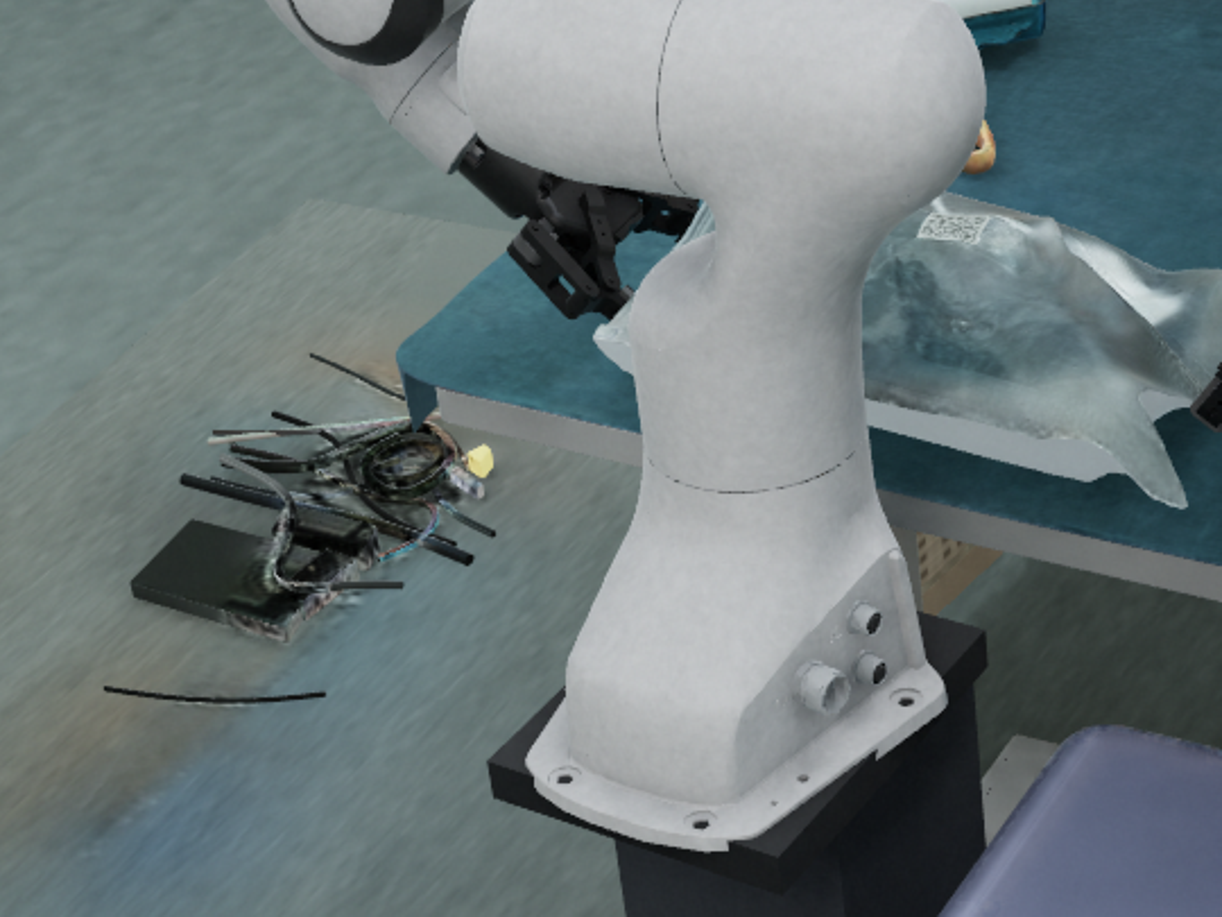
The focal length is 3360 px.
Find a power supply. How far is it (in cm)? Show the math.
Location: (356, 544)
Edge pixels: (294, 529), (379, 550)
Apparent size = √((379 − 294)² + (550 − 529)²) = 88 px
Actual size ≈ 8.5 cm
Depth = focal length × actual size / apparent size = 3360 × 8.5 / 88 = 324.5 cm
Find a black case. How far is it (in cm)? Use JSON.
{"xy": [241, 576], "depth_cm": 319.6}
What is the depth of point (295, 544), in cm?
323.3
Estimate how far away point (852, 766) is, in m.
1.636
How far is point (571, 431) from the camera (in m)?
2.001
